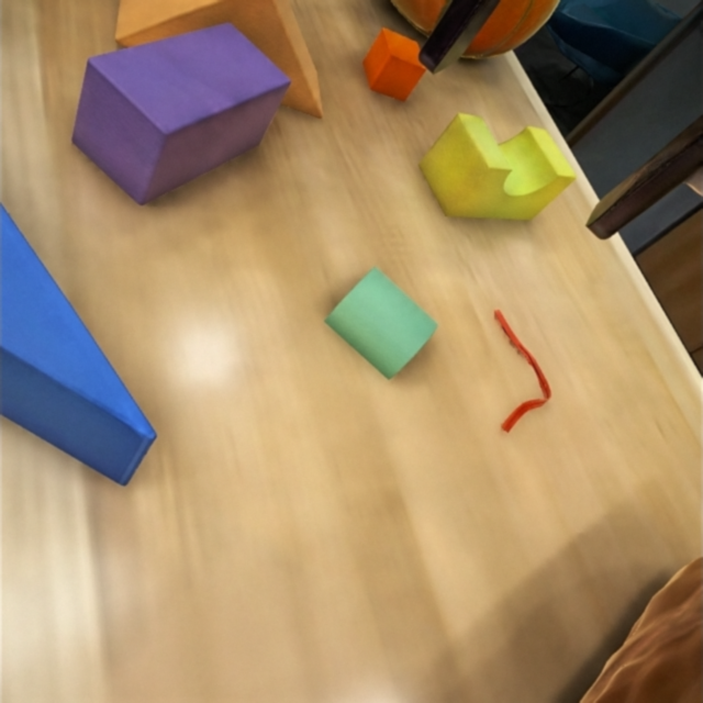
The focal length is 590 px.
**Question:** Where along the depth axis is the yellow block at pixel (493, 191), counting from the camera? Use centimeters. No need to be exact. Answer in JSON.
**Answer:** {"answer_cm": 32}

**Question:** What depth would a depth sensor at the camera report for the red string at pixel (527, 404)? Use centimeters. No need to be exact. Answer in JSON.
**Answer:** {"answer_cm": 27}

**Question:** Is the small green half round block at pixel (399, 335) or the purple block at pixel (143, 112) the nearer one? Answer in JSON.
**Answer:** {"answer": "purple block"}

